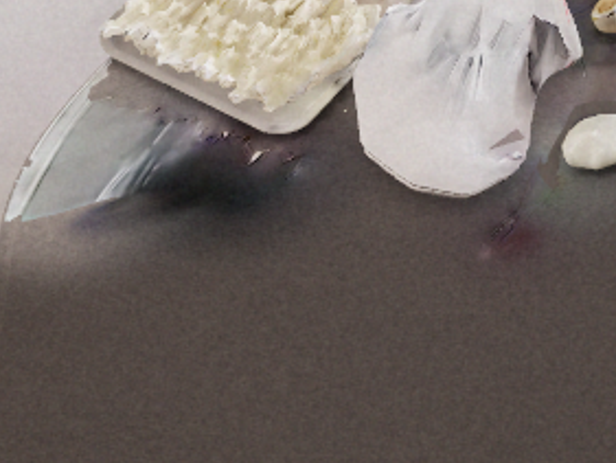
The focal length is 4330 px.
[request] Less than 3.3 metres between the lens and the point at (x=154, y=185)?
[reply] no
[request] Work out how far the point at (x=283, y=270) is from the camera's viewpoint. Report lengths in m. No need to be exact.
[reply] 4.4
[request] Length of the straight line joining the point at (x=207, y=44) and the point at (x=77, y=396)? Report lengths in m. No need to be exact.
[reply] 0.5
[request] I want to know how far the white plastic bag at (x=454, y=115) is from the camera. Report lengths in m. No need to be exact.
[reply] 4.4
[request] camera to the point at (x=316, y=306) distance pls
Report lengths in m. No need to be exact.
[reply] 4.3
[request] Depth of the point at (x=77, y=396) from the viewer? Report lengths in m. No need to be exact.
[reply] 4.3
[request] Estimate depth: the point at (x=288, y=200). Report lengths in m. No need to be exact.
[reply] 4.4
